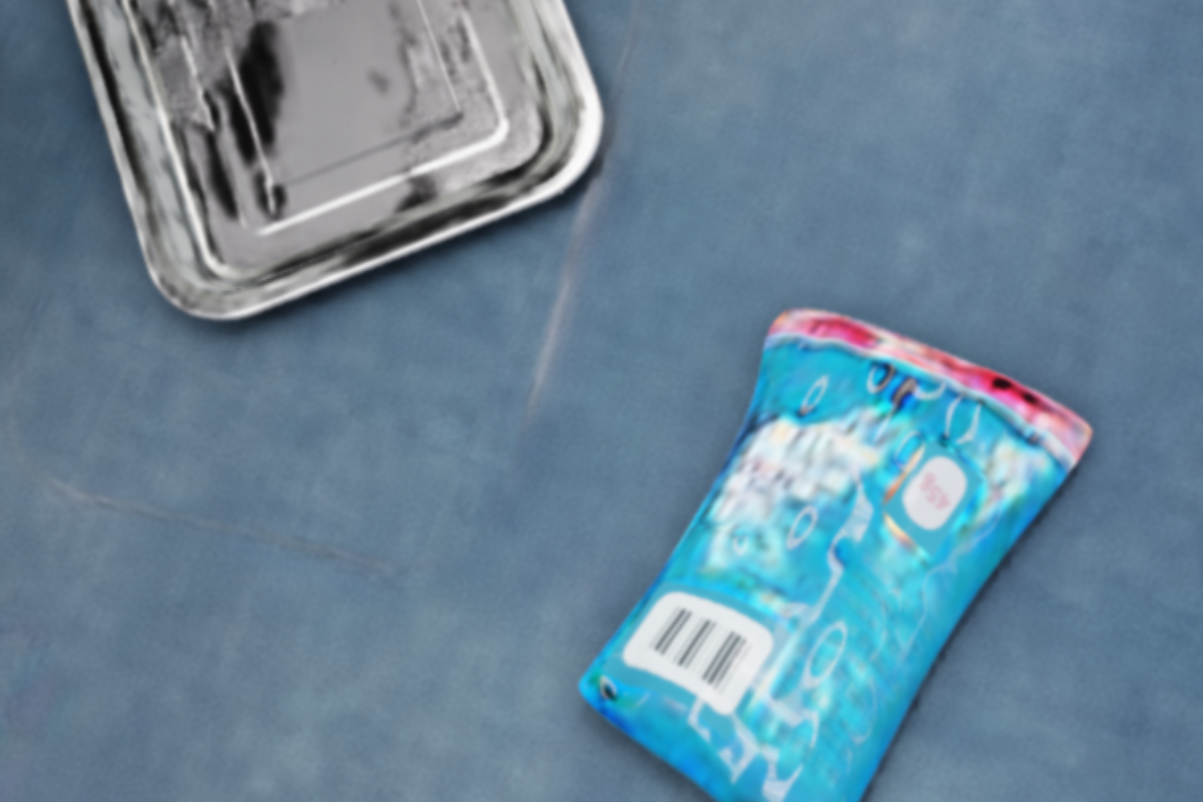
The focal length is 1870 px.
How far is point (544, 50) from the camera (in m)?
0.734
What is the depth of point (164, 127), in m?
0.758
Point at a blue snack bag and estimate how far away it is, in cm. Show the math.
Position in the image: (822, 593)
Endpoints: (699, 788), (947, 353)
Size in pixels = sqrt((947 - 699)**2 + (788 - 353)**2) = 501 px
True size ~ 17.9 cm
Depth = focal length * true size / size in pixels = 1870 * 17.9 / 501 = 66.8 cm
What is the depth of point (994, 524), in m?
0.655
